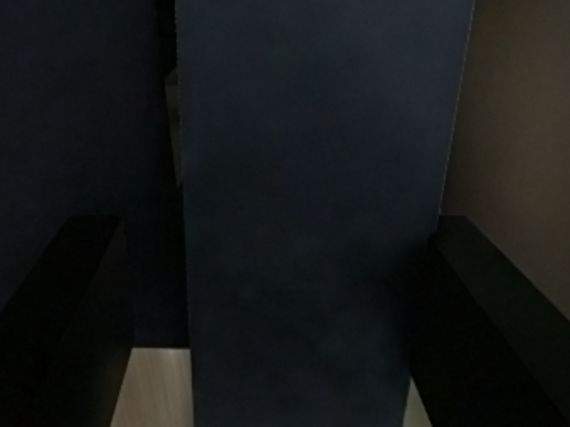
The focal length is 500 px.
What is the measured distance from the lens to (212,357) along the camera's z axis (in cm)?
7.3

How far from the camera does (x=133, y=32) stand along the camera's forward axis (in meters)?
0.07

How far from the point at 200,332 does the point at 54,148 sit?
0.119 feet

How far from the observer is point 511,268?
0.06 metres

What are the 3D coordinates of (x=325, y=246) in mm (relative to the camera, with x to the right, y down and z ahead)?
(5, 4, 64)

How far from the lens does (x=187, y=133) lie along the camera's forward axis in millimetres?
58

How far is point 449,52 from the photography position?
0.180 ft

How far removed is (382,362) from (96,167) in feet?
0.17

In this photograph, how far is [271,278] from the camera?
66 mm

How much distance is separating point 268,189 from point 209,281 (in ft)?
0.05

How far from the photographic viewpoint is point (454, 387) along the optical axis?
5.7 centimetres

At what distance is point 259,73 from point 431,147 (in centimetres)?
2.1

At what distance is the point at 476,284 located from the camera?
0.176 ft

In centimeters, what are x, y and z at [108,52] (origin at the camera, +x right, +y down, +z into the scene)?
(-2.6, -2.3, 6.9)

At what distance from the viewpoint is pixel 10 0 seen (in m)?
0.07

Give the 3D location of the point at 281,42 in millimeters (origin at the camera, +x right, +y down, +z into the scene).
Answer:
(-1, -19, 54)

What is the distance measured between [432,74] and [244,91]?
0.02 metres
